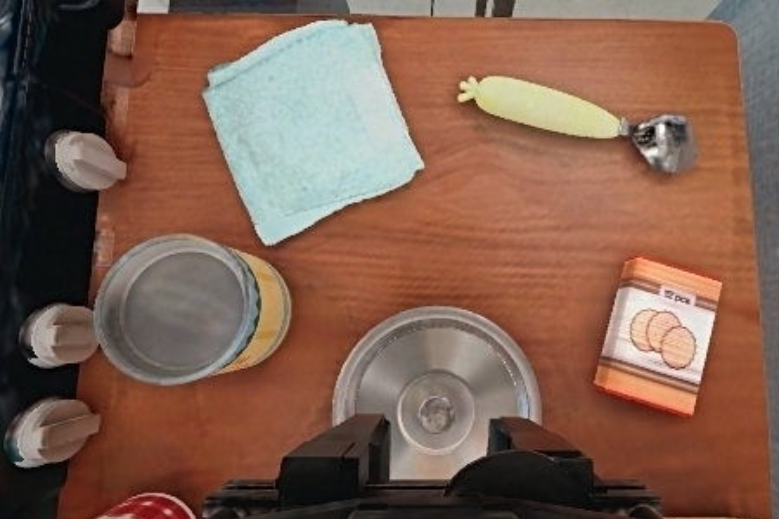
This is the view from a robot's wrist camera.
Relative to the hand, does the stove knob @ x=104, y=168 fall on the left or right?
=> left
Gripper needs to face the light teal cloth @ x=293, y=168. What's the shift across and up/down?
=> left 86 millimetres, then up 133 millimetres
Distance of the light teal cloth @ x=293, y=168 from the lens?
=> 228 millimetres
